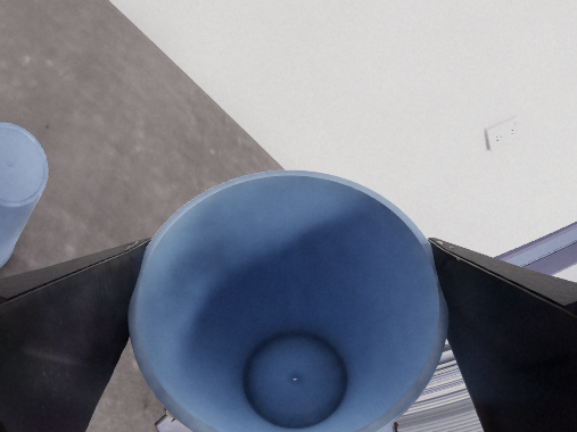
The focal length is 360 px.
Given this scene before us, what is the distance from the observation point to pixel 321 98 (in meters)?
0.647

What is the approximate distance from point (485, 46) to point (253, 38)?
428 millimetres

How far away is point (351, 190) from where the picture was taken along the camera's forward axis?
109mm

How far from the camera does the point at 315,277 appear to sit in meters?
0.147

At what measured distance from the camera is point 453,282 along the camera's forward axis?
78 mm

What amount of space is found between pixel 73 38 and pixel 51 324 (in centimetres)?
45.2

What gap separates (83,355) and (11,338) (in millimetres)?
21

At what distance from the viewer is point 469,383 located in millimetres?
69

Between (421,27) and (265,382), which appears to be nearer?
(265,382)

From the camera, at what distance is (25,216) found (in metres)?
0.180

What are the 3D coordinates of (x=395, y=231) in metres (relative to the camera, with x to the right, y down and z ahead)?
(0.032, 0.005, 0.104)

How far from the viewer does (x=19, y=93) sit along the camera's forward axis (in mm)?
277

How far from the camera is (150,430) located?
279mm

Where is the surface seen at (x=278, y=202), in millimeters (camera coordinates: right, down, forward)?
(-3, -4, 120)

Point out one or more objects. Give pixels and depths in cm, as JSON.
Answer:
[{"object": "blue cup", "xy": [296, 283], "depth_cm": 15.3}]

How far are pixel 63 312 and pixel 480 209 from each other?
114.2 cm

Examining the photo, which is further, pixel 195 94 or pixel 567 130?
pixel 567 130

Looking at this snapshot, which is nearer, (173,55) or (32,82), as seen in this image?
(32,82)
